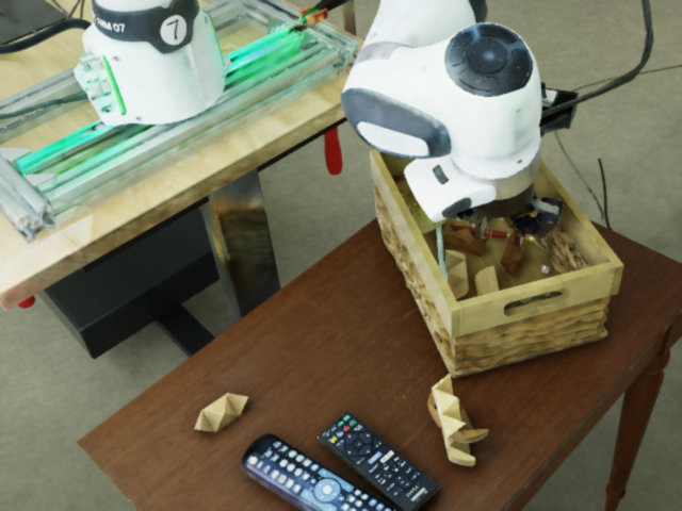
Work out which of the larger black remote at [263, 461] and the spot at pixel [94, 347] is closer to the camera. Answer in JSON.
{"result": "larger black remote at [263, 461]"}
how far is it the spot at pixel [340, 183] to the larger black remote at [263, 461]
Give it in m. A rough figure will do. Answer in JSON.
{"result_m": 1.3}
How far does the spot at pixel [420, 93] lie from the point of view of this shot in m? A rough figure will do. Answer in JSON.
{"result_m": 0.7}
